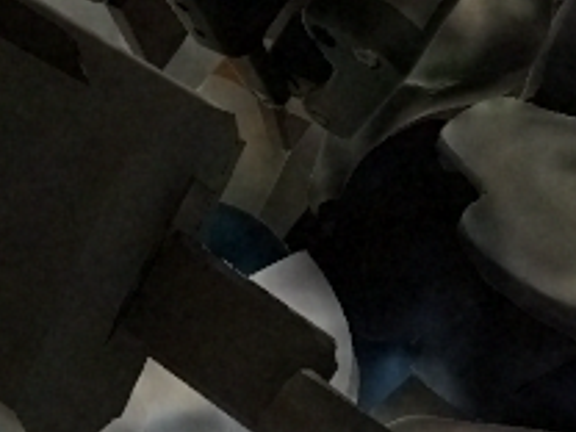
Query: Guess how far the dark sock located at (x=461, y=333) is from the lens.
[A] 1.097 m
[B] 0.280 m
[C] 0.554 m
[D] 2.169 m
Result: B
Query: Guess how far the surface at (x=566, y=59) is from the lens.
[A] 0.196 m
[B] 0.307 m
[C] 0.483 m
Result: B
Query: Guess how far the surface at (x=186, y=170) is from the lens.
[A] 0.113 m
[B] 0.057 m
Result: A
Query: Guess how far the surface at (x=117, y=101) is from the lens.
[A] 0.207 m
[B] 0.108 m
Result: B
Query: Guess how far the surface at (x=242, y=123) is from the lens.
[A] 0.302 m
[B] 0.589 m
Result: A
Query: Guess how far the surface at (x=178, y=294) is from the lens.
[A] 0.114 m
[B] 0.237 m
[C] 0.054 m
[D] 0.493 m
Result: A
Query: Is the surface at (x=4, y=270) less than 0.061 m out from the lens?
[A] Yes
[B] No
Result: B
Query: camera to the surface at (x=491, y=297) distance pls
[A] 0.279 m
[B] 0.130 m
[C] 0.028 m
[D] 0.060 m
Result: A
